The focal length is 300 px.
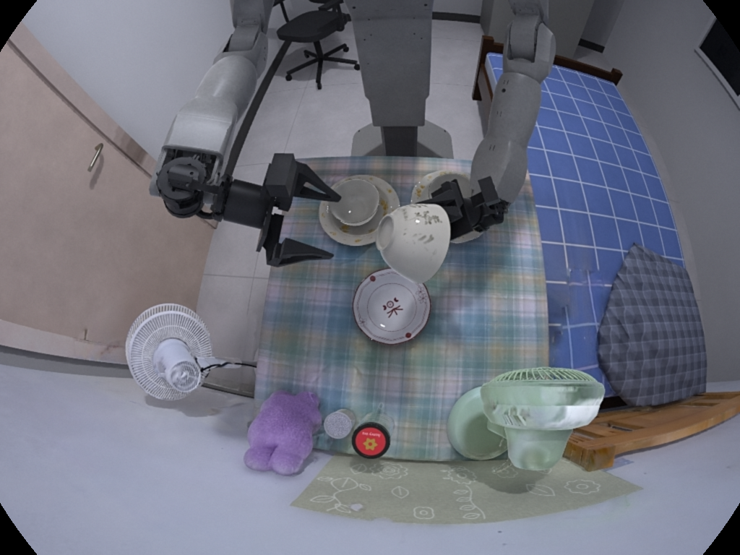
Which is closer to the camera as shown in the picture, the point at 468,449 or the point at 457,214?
the point at 457,214

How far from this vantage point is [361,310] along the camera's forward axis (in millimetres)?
705

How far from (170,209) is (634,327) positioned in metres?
1.375

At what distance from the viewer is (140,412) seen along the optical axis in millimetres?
625

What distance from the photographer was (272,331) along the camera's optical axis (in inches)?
29.03

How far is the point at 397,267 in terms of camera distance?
439 millimetres

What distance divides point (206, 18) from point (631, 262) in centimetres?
262.3

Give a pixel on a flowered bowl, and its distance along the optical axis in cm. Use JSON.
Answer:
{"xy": [405, 243], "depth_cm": 40.9}

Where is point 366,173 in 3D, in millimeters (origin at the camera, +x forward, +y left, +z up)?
(840, 10, 304)

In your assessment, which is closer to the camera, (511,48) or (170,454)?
(170,454)

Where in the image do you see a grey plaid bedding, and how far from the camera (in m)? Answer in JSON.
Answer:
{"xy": [658, 319], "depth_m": 0.771}

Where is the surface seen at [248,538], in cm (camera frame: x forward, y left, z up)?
(24.6, 14.9, -32.0)

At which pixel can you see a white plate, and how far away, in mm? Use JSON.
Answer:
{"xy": [397, 298], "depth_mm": 720}

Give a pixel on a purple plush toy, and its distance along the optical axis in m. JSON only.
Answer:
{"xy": [287, 446], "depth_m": 0.507}

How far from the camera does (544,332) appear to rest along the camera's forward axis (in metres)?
0.657

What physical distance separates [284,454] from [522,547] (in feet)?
1.446

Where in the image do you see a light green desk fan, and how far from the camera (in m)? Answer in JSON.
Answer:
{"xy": [481, 428], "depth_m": 0.587}

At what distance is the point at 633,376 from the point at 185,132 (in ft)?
4.638

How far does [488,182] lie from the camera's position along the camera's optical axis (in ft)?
1.471

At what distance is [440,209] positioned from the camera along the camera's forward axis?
17.00 inches

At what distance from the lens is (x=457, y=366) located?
0.663 metres

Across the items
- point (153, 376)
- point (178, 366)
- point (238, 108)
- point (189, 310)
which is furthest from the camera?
point (189, 310)
